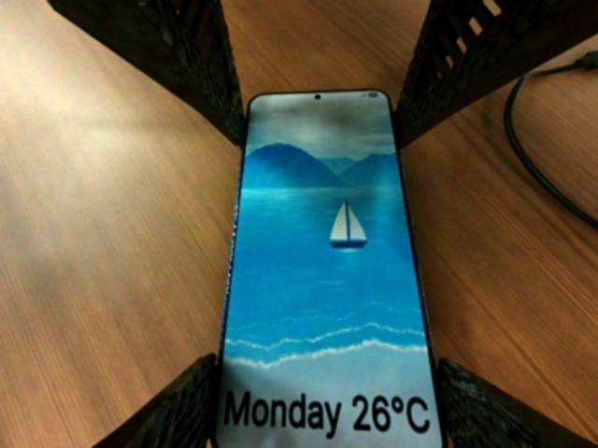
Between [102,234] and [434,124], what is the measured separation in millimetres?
180

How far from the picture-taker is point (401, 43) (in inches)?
6.72

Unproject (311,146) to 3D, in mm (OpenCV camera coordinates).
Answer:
(6, -38, 112)

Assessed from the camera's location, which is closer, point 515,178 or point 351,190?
point 351,190

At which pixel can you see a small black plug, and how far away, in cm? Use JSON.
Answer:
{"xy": [590, 57], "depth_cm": 16.1}

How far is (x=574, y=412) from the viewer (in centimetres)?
11.2

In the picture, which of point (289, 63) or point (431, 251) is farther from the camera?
point (289, 63)

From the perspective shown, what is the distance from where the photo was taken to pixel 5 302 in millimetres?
122

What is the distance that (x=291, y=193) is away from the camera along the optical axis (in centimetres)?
10.3

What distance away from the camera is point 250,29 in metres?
0.173

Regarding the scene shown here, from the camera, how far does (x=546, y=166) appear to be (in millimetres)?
146

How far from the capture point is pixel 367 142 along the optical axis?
0.110 meters

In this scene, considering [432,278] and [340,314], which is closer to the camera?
[340,314]

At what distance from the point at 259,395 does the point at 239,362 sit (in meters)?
0.012

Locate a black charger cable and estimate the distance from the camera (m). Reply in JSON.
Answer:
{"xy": [507, 115], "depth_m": 0.136}

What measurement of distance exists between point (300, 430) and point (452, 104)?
4.81 inches

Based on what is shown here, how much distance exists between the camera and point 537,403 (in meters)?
0.113

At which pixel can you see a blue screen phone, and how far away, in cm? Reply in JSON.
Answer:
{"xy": [337, 280], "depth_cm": 8.9}

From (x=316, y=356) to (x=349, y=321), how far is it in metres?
0.017

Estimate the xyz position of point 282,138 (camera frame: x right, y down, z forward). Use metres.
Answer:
(-0.008, -0.043, 0.114)
